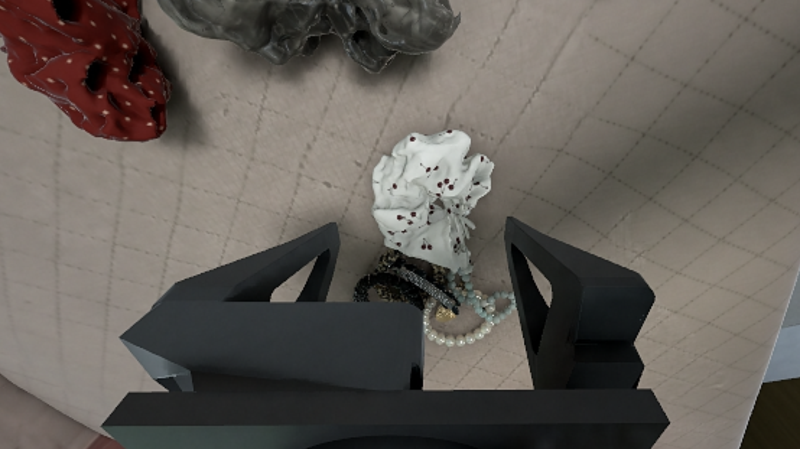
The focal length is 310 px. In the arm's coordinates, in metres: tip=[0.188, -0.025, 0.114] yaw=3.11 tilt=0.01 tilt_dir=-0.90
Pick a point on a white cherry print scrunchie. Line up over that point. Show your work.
White cherry print scrunchie: at (410, 204)
Going straight down, the gripper lands at: (424, 198)
Error right in the picture ~ -0.008 m
Error up in the picture ~ -0.003 m
Picture right, in the arm's axes = (cos(yaw), sin(yaw)) = (cos(3.11), sin(3.11)) = (-1.000, 0.032)
Picture up, in the arm's axes = (-sin(yaw), cos(yaw)) = (-0.032, -1.000)
Move = error right * picture right + error up * picture up = -0.008 * (-1.000, 0.032) + (-0.003) * (-0.032, -1.000) = (0.008, 0.003) m
New position = tip + move = (0.188, -0.025) + (0.008, 0.003) = (0.196, -0.022) m
Distance to move = sqrt(0.008**2 + 0.003**2) = 0.009 m
Already lined up (within 0.02 m)? 0.009 < 0.02, so yes
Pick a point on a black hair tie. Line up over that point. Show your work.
Black hair tie: at (360, 289)
Going straight down, the gripper lands at: (424, 198)
Error right in the picture ~ -0.050 m
Error up in the picture ~ -0.082 m
Picture right, in the arm's axes = (cos(yaw), sin(yaw)) = (cos(3.11), sin(3.11)) = (-1.000, 0.032)
Picture up, in the arm's axes = (-sin(yaw), cos(yaw)) = (-0.032, -1.000)
Move = error right * picture right + error up * picture up = -0.050 * (-1.000, 0.032) + (-0.082) * (-0.032, -1.000) = (0.053, 0.080) m
New position = tip + move = (0.188, -0.025) + (0.053, 0.080) = (0.241, 0.055) m
Distance to move = sqrt(0.053**2 + 0.080**2) = 0.096 m
Already lined up (within 0.02 m)? 0.096 >= 0.02, so no
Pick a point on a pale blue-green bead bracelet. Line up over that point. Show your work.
Pale blue-green bead bracelet: at (470, 302)
Going straight down, the gripper lands at: (424, 198)
Error right in the picture ~ 0.032 m
Error up in the picture ~ -0.093 m
Picture right, in the arm's axes = (cos(yaw), sin(yaw)) = (cos(3.11), sin(3.11)) = (-1.000, 0.032)
Picture up, in the arm's axes = (-sin(yaw), cos(yaw)) = (-0.032, -1.000)
Move = error right * picture right + error up * picture up = 0.032 * (-1.000, 0.032) + (-0.093) * (-0.032, -1.000) = (-0.029, 0.094) m
New position = tip + move = (0.188, -0.025) + (-0.029, 0.094) = (0.159, 0.069) m
Distance to move = sqrt((-0.029)**2 + 0.094**2) = 0.098 m
Already lined up (within 0.02 m)? 0.098 >= 0.02, so no
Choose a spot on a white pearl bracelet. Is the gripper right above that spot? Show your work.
White pearl bracelet: at (452, 341)
Going straight down, the gripper lands at: (424, 198)
Error right in the picture ~ 0.020 m
Error up in the picture ~ -0.151 m
Picture right, in the arm's axes = (cos(yaw), sin(yaw)) = (cos(3.11), sin(3.11)) = (-1.000, 0.032)
Picture up, in the arm's axes = (-sin(yaw), cos(yaw)) = (-0.032, -1.000)
Move = error right * picture right + error up * picture up = 0.020 * (-1.000, 0.032) + (-0.151) * (-0.032, -1.000) = (-0.015, 0.152) m
New position = tip + move = (0.188, -0.025) + (-0.015, 0.152) = (0.173, 0.127) m
Distance to move = sqrt((-0.015)**2 + 0.152**2) = 0.153 m
Lined up (within 0.02 m)? 0.153 >= 0.02, so no
